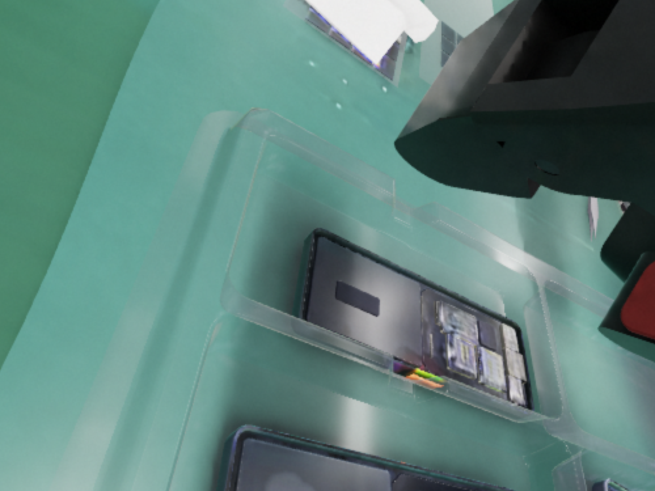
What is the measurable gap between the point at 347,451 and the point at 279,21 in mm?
262

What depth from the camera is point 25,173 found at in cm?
19.4

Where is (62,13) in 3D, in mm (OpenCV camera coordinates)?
(-120, -105, 247)

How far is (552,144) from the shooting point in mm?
103

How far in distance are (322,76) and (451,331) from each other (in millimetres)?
176

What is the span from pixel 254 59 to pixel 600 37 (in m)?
0.229

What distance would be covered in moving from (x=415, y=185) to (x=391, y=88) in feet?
0.288

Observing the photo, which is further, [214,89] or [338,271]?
[214,89]

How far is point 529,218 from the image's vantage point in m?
0.369

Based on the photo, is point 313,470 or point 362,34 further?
point 362,34

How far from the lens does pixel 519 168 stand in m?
0.122

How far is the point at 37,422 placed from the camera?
0.482ft

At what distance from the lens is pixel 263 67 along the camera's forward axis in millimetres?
296

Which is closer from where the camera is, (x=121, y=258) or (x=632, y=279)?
(x=121, y=258)

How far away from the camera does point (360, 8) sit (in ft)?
1.221

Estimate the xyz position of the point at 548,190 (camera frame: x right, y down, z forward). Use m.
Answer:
(0.176, -0.044, 0.412)

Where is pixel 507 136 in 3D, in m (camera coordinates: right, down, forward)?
(0.039, -0.023, 0.112)

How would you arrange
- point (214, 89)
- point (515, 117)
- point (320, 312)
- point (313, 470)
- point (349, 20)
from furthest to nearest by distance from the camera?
1. point (349, 20)
2. point (214, 89)
3. point (320, 312)
4. point (313, 470)
5. point (515, 117)

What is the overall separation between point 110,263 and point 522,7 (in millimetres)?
149

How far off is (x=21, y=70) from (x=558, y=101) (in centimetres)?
21.1

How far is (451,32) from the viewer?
48.0cm

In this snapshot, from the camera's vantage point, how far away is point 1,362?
0.516 feet

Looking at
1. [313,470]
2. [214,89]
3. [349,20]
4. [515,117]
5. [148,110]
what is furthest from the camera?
[349,20]
